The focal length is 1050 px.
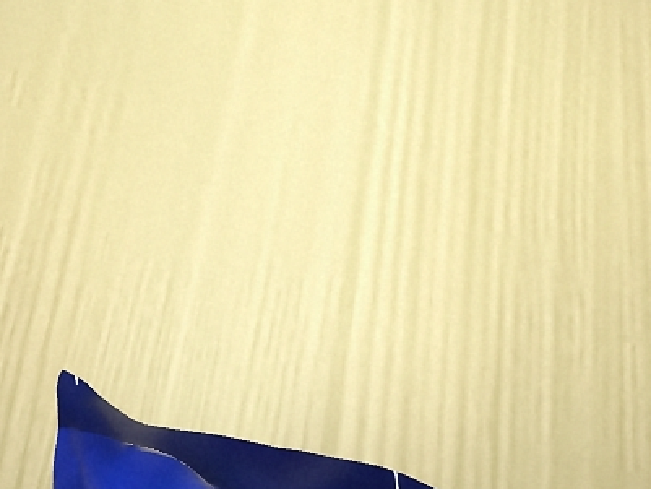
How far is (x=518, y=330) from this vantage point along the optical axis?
30.7 cm

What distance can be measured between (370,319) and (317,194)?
0.149ft

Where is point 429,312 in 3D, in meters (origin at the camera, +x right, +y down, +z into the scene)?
(0.031, 0.020, 0.311)

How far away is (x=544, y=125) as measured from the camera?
338mm

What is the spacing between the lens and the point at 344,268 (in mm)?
318

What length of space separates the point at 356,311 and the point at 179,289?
0.054 meters

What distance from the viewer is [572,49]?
35.1 cm

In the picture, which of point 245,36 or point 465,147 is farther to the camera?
point 245,36

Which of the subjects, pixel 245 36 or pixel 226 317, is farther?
pixel 245 36

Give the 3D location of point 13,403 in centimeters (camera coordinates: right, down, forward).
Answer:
(-9.0, 4.6, 30.2)

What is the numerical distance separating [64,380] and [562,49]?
22.9cm

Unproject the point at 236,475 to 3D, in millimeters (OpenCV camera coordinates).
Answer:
(-14, 36, 166)

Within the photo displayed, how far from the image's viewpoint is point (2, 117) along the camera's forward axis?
1.138 feet

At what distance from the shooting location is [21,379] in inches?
12.03

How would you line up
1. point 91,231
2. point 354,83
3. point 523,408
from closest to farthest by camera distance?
point 523,408 → point 91,231 → point 354,83

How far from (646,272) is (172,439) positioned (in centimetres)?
18.7

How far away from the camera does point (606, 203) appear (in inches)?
12.78

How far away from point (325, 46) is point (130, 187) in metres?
0.083

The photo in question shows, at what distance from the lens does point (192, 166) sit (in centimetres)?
33.6

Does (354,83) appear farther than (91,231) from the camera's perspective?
Yes

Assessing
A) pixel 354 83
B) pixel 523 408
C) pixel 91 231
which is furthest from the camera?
pixel 354 83

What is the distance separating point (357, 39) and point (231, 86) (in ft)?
0.153

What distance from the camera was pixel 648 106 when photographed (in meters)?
0.340
